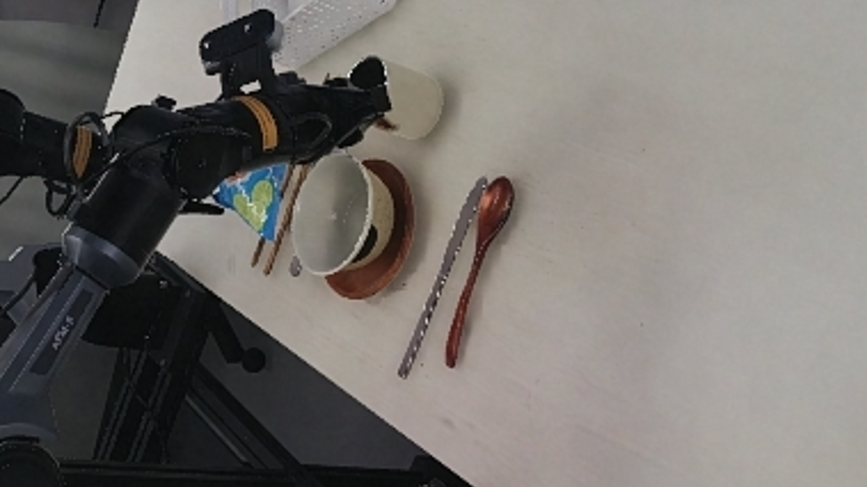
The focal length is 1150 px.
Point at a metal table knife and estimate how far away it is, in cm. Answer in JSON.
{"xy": [463, 220], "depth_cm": 109.7}
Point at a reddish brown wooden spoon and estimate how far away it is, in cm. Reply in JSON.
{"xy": [502, 195], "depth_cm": 106.0}
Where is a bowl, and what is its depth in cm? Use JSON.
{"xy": [332, 229], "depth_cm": 120.4}
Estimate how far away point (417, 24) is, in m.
1.198
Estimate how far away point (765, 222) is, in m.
0.860
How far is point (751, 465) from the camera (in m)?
0.837
